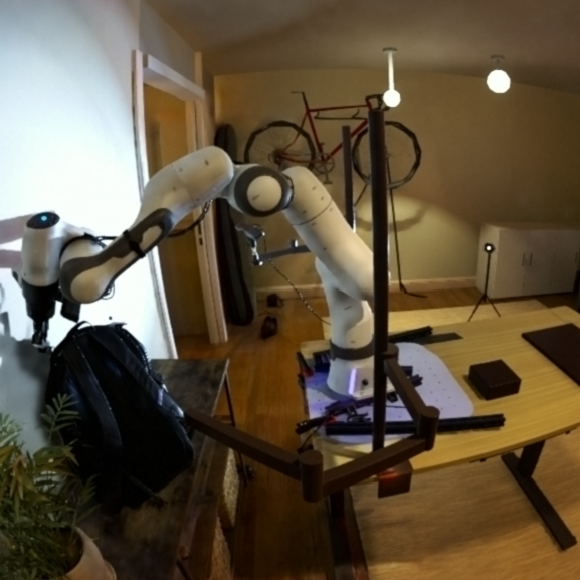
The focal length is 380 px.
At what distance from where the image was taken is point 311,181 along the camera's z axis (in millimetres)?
793

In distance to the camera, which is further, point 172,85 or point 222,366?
point 172,85

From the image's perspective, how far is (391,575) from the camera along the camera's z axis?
3.960 feet

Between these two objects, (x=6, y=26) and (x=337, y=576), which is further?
(x=337, y=576)

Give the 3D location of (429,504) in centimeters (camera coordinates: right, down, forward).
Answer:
(64.7, 103.2, 153.2)

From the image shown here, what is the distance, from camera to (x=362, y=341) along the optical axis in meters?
0.964

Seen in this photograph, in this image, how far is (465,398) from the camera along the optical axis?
951 millimetres

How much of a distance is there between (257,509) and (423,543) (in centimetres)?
79.3

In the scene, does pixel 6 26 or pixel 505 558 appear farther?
pixel 505 558

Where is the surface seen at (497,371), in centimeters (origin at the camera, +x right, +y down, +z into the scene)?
(59.9, 24.2, 97.6)

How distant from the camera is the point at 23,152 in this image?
0.774m

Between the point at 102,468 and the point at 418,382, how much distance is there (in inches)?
34.83

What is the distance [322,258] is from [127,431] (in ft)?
2.142

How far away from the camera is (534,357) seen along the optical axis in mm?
1088

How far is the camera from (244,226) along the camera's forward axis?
1.316 m

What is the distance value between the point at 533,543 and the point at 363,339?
1.338 m

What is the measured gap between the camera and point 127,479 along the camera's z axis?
81.1 cm
